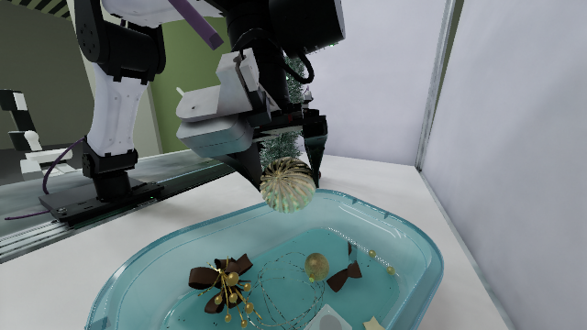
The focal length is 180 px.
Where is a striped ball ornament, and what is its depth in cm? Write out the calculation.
Location: (284, 174)
Edge pixels: (287, 156), (287, 213)
Apparent size = 213 - 156 = 57 px
Real size ≈ 7.4 cm
Depth = focal length * real size / apparent size = 180 * 7.4 / 57 = 23.4 cm
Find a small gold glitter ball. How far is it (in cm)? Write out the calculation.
Location: (322, 263)
Edge pixels: (304, 268), (329, 268)
Apparent size = 329 - 304 = 25 px
Real size ≈ 3.7 cm
Depth = focal length * real size / apparent size = 180 * 3.7 / 25 = 26.6 cm
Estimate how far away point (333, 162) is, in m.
0.928
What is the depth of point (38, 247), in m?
0.334
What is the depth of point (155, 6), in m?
0.227
